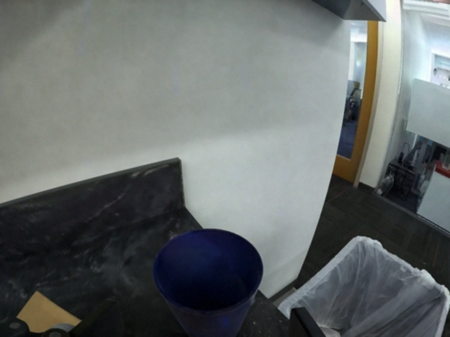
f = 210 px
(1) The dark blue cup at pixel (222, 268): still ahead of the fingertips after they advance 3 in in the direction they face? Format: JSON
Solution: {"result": true}
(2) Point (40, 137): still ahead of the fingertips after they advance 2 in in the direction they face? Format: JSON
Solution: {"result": true}
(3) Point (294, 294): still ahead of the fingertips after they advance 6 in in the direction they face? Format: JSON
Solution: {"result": true}
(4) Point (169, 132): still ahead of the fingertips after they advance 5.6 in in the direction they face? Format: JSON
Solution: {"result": true}
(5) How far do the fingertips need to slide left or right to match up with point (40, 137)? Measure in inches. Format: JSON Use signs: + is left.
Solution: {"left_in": 10.2}
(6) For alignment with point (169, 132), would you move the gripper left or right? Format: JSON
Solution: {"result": "left"}
